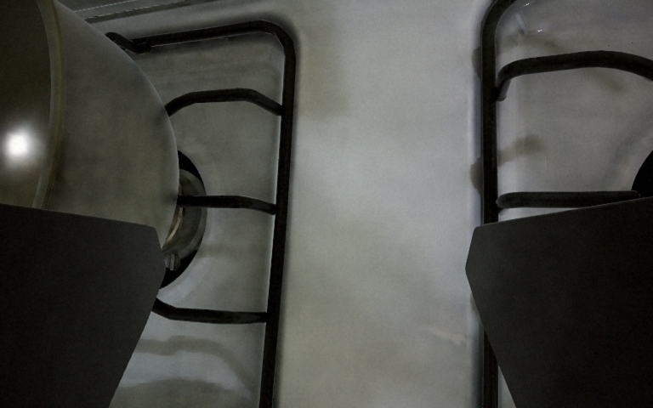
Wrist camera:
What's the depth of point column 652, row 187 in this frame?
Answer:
274 mm.
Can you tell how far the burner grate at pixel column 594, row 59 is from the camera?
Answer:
196 mm.
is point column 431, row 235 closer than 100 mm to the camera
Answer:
No.
